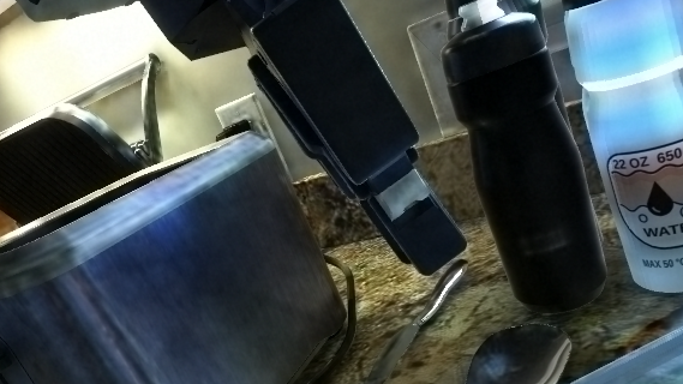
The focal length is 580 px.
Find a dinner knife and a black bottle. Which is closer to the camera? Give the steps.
Dinner knife: pixel (401, 342), depth ≈ 47.2 cm
Black bottle: pixel (519, 167), depth ≈ 38.5 cm
Depths: 38.5 < 47.2
Closer: black bottle
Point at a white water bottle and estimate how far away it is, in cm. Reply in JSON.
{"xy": [646, 132], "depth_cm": 35.3}
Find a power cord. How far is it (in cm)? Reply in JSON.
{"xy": [327, 371], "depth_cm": 47.0}
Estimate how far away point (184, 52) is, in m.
0.232
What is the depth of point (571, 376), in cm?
36.1
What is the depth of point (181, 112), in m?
0.826
